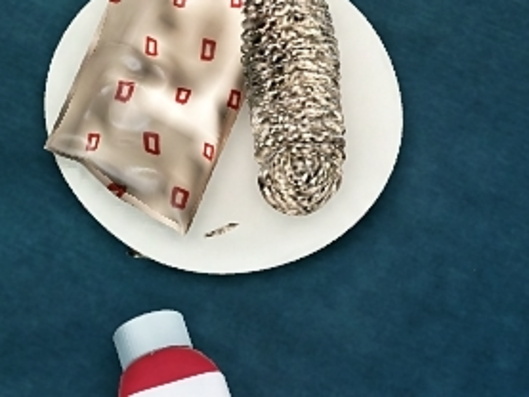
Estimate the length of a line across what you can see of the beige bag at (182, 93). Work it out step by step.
Actual size ≈ 9.3 cm
Edge pixels: (87, 51), (236, 117)
Size in pixels = √((236 - 87)² + (117 - 51)²) = 163 px
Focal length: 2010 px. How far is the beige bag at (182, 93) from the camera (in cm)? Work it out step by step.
Distance from the camera = focal length × actual size / size in pixels = 2010 × 9.3 / 163 = 114.7 cm
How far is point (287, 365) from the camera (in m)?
1.107
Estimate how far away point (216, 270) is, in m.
1.117
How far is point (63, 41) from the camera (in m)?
1.175
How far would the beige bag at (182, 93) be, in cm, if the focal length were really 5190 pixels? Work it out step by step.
Distance from the camera = focal length × actual size / size in pixels = 5190 × 9.3 / 163 = 296.1 cm
